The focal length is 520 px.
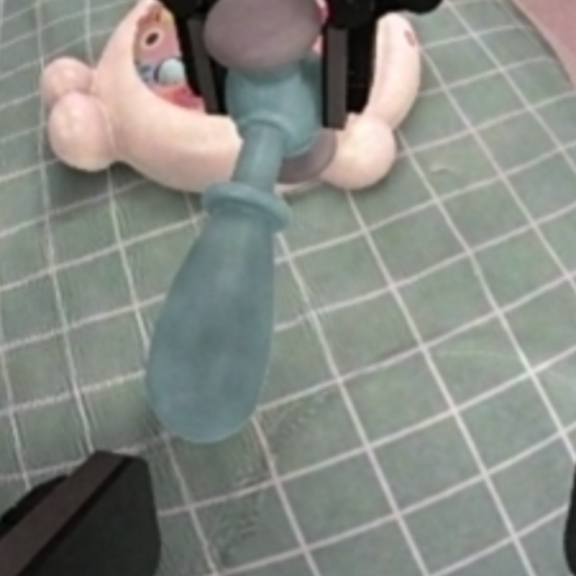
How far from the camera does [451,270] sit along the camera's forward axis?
0.28 meters

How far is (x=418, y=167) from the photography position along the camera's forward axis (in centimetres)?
30.9

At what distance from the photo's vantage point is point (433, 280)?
0.920ft

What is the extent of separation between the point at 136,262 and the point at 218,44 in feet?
0.64

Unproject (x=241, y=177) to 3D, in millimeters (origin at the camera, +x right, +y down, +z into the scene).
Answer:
(-13, -31, 146)

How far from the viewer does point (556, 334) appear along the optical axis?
0.26 meters

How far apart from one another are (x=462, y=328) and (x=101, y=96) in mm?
255

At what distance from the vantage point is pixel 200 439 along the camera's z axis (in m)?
0.13

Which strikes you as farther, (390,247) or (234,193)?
(390,247)

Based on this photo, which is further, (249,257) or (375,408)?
(375,408)

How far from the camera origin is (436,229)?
291mm

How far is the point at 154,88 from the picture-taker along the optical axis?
0.943 feet

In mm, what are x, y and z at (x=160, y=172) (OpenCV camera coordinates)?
(-76, -65, 299)

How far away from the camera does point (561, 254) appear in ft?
0.90

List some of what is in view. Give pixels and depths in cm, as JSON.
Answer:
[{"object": "blue toy hammer", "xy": [206, 357], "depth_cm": 12.3}]

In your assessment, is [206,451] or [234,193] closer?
[234,193]

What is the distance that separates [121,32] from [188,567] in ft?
1.05

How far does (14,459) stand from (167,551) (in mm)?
103
